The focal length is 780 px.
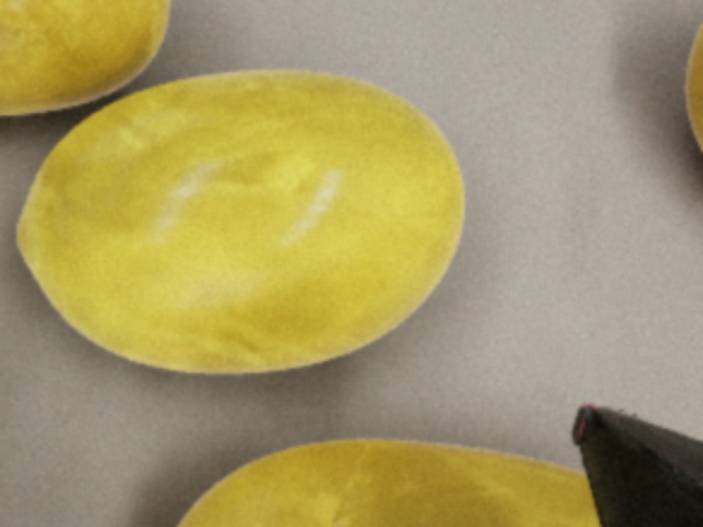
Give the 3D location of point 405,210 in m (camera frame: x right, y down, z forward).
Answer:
(0.007, -0.007, 0.115)

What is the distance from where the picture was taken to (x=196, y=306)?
113 millimetres

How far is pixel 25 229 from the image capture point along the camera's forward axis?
119mm

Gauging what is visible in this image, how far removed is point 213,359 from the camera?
0.407ft

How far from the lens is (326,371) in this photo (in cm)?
15.5

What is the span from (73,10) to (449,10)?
0.295ft

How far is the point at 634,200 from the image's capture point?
7.19 inches

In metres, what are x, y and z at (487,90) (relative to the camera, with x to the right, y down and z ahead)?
(0.029, -0.037, 0.182)

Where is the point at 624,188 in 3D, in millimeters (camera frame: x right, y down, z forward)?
(58, -15, 183)

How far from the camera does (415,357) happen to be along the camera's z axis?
16.1cm

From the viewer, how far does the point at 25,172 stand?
15.2cm

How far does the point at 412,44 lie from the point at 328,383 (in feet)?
0.257

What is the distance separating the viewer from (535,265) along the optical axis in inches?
6.80

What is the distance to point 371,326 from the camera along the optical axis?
0.421 feet

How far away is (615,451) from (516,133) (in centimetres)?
10.4
